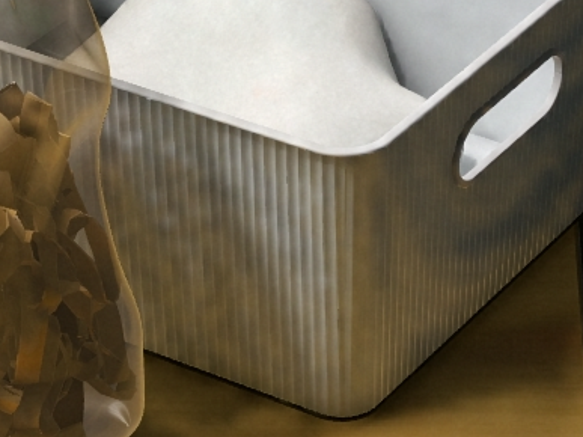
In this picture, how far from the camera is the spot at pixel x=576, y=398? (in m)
1.61 m
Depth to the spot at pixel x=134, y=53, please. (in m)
1.82 m
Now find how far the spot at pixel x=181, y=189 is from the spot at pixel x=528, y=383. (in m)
0.20 m
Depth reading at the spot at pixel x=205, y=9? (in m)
1.82 m
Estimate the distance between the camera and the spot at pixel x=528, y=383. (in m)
1.62 m
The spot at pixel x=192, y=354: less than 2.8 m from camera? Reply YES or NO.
YES
